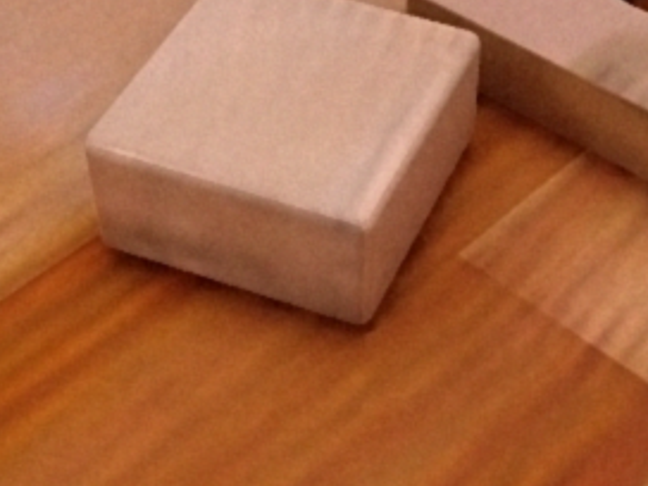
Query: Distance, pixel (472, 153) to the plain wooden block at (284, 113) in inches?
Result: I'd say 1.0 in.
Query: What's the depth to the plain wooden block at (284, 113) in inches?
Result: Approximately 5.4 in.
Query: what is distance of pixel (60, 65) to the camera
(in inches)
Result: It's about 6.6 in away.
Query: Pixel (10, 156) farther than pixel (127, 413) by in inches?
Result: Looks like 0.9 in.
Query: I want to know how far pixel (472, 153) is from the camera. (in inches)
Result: 6.1 in from the camera.
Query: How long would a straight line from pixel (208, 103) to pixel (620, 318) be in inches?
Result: It comes to 1.8 in.
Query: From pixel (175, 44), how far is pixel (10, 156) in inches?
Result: Best guess: 1.0 in.
